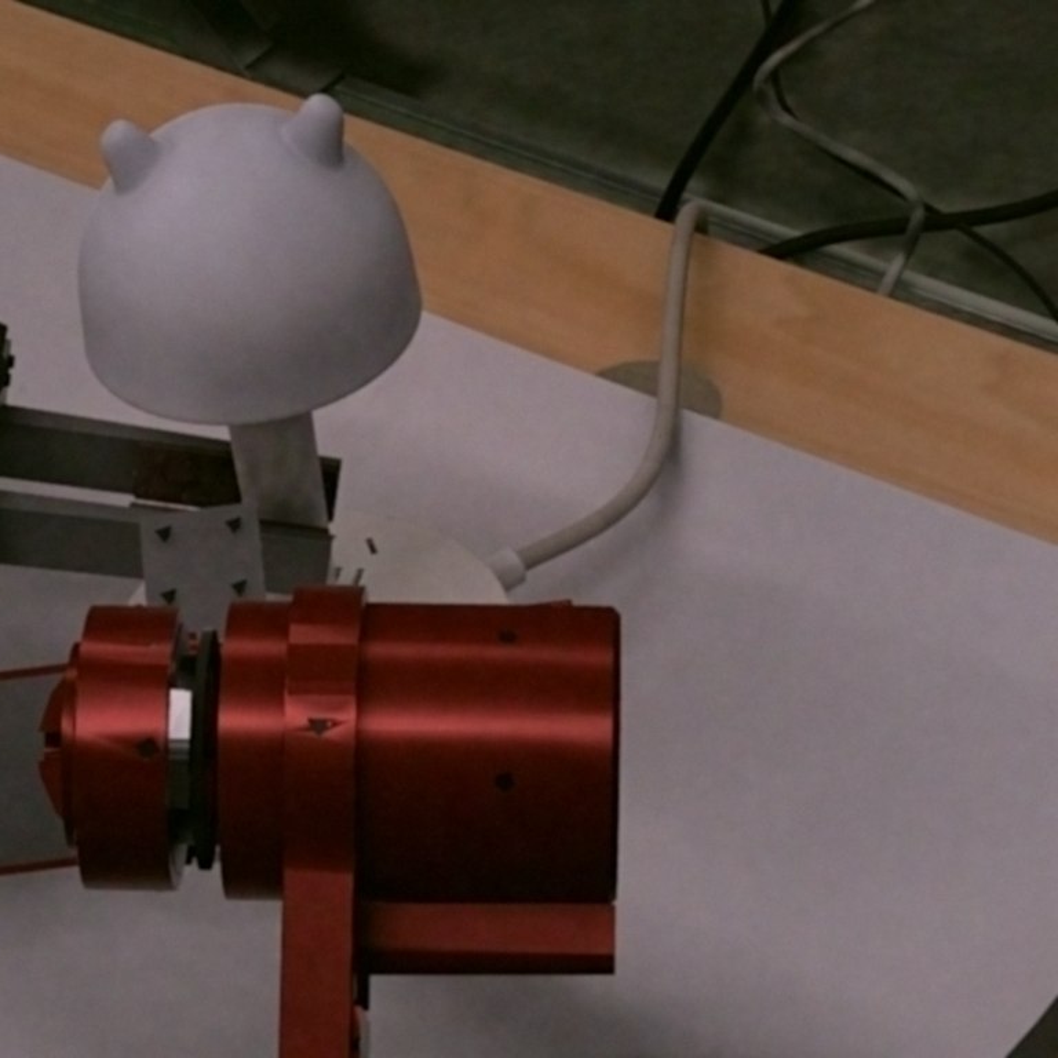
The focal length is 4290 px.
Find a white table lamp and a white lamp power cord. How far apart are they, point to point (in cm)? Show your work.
White table lamp: at (263, 236), depth ≈ 106.1 cm
White lamp power cord: at (528, 555), depth ≈ 121.6 cm
Gap in the image plane ≈ 10.8 cm
Depth gap = 121.6 − 106.1 = 15.5 cm
Distance = √(gap in the image plane² + depth gap²) = √(10.8² + 15.5²) = 18.9 cm
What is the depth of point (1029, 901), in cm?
113.4
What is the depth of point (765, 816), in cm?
117.1
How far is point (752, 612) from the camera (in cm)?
123.7
